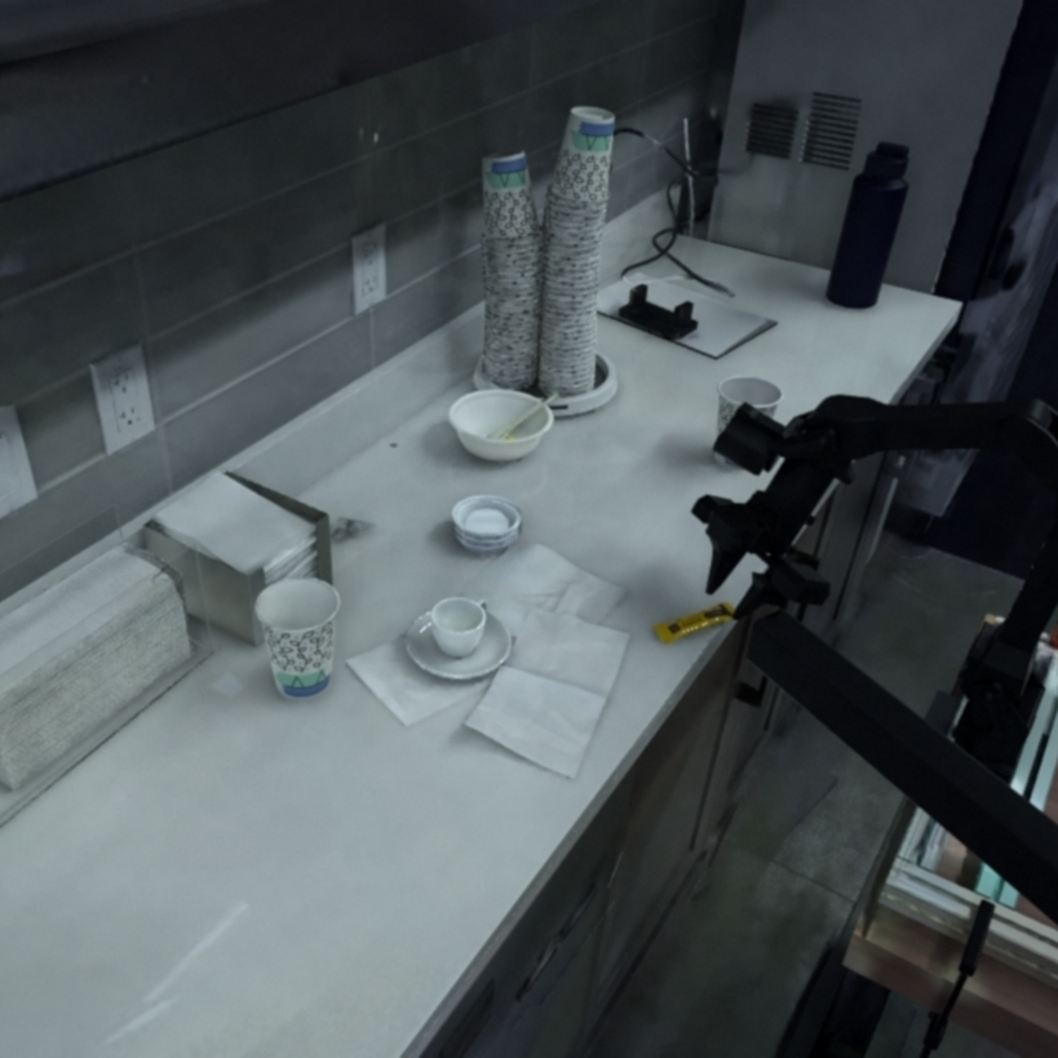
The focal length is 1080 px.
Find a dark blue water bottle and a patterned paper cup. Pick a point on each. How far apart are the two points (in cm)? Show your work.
Dark blue water bottle: at (863, 285), depth ≈ 196.4 cm
Patterned paper cup: at (292, 620), depth ≈ 119.8 cm
Gap in the image plane ≈ 109.8 cm
Depth gap = 196.4 - 119.8 = 76.6 cm
Straight-line distance = sqrt(gap in the image plane^2 + depth gap^2) = sqrt(109.8^2 + 76.6^2) = 133.9 cm
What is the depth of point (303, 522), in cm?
128.2
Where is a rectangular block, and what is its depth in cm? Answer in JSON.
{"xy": [18, 744], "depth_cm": 103.8}
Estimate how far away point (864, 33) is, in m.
1.916
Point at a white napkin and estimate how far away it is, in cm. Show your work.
Pixel: (561, 723)
Opposite edges: (485, 695), (590, 737)
Size in pixels = sqrt((590 - 485)^2 + (737 - 695)^2) = 113 px
Actual size ≈ 12.3 cm
Distance = focal length * actual size / size in pixels = 1080 * 12.3 / 113 = 117.6 cm
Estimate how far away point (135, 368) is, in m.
1.190
